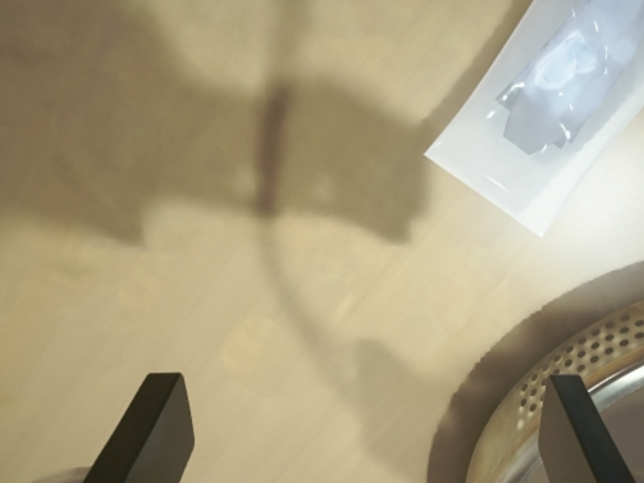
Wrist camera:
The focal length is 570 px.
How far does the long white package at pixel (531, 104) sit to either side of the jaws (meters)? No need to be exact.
right 0.05

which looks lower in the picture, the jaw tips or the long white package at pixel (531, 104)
The jaw tips.

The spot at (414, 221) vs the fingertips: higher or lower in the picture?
Higher.

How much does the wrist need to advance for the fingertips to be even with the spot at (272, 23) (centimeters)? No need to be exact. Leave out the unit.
7

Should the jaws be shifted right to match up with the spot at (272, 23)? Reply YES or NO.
NO.

